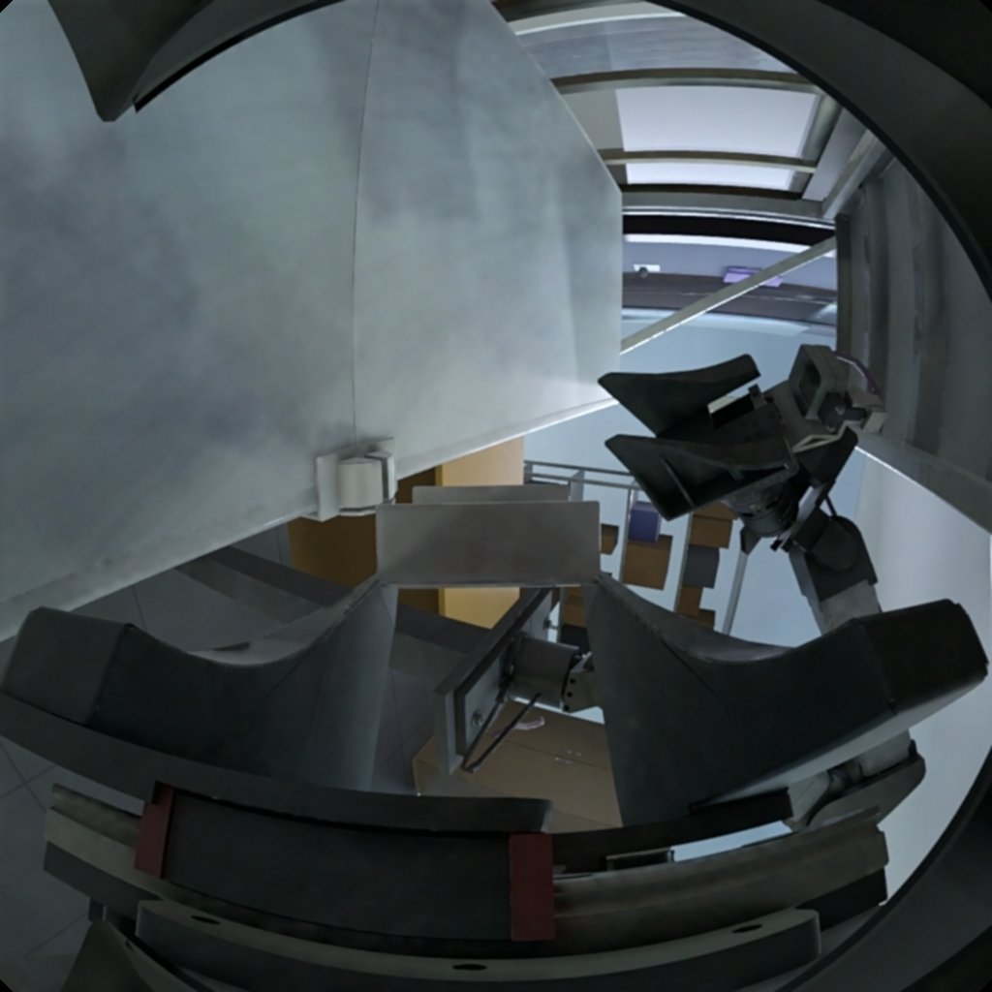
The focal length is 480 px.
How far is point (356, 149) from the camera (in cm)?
18.6
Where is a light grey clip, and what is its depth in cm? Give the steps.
Position in the image: (462, 548)
Edges: (377, 536), (600, 536)
Size in pixels = 600 - 377 = 223 px
Real size ≈ 6.0 cm
Distance = focal length × real size / size in pixels = 480 × 6.0 / 223 = 12.9 cm
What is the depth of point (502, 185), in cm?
32.8
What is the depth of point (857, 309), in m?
0.59
